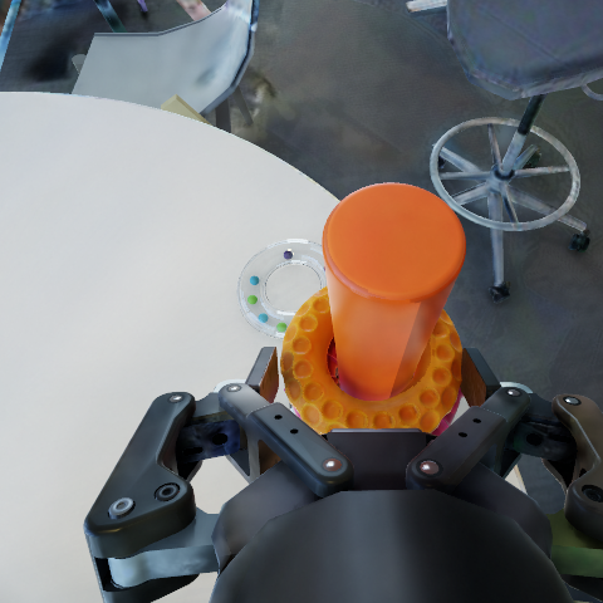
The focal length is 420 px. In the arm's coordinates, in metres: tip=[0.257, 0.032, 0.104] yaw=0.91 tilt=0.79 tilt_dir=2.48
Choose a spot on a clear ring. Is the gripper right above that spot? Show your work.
Clear ring: at (254, 313)
Going straight down, the gripper lands at: (366, 391)
Offset right in the picture ≈ -0.078 m
Offset up in the picture ≈ 0.055 m
Picture right, in the arm's axes = (cos(yaw), sin(yaw)) = (cos(0.91), sin(0.91)) = (0.614, 0.790)
Picture up, in the arm's axes = (-sin(yaw), cos(yaw)) = (-0.790, 0.614)
Move = offset right × picture right + offset up × picture up = -0.078 × (0.614, 0.790) + 0.055 × (-0.790, 0.614) = (-0.091, -0.028) m
Goal = tip + move = (0.257, 0.032) + (-0.091, -0.028) = (0.166, 0.004) m
Length of the move = √((-0.091)² + (-0.028)²) = 0.095 m
Lined up (within 0.02 m)? 0.095 ≥ 0.02, so no
